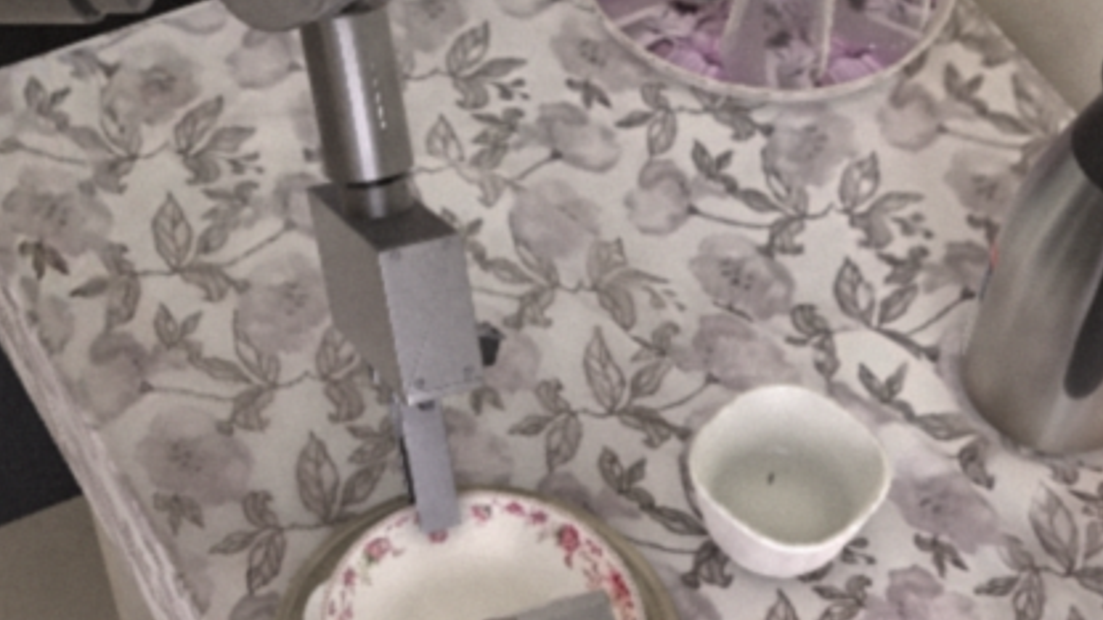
Query: Give your best guess for how wide the small white bowl located at column 770, row 475 is.
Result: 0.11 metres.
Query: Need depth of the small white bowl located at column 770, row 475 from the camera.
Result: 1.22 metres.
Query: Find the depth of the steel thermos jug located at column 1080, row 369.
Result: 1.09 metres.
